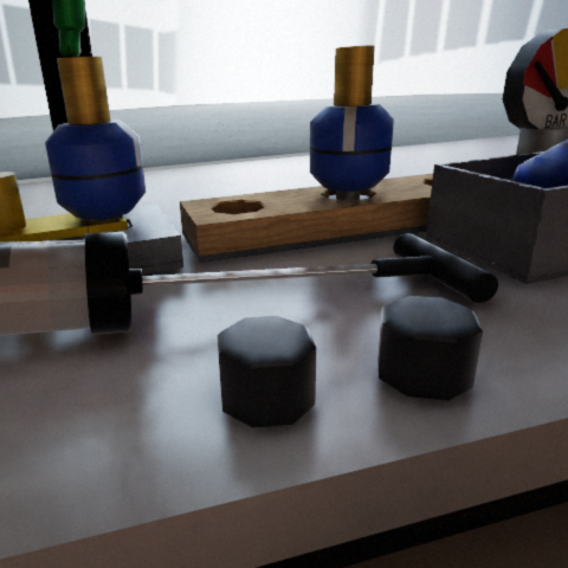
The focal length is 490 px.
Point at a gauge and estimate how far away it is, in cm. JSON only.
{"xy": [565, 90], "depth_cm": 30.3}
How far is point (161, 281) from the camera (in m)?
0.194
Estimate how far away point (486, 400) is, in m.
0.146
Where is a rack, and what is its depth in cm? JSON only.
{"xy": [207, 237], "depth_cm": 25.8}
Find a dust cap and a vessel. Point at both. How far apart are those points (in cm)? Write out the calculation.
Dust cap: pixel (431, 360), depth ≈ 14.2 cm
Vessel: pixel (362, 149), depth ≈ 26.6 cm
Difference across the image ≈ 9.6 cm
Depth difference = 26.6 − 14.2 = 12.4 cm
Straight-line distance = √(difference across the image² + depth difference²) = √(9.6² + 12.4²) = 15.7 cm
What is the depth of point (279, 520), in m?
0.123
